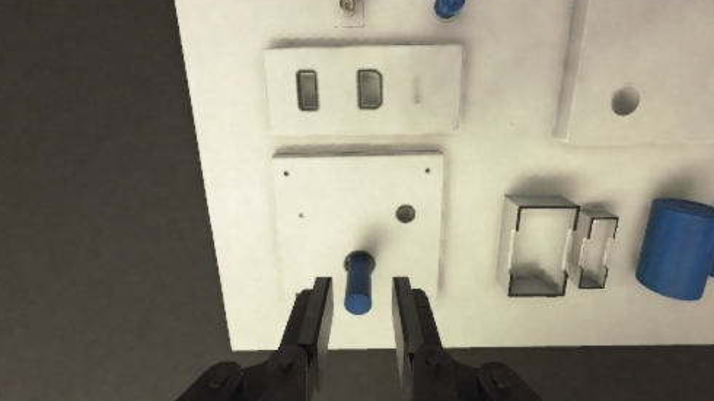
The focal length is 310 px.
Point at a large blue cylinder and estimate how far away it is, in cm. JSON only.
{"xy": [682, 266], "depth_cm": 18.9}
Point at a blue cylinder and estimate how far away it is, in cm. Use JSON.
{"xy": [357, 293], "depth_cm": 17.2}
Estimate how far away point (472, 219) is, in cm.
21.4
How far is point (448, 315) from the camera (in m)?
0.235
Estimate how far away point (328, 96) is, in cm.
18.3
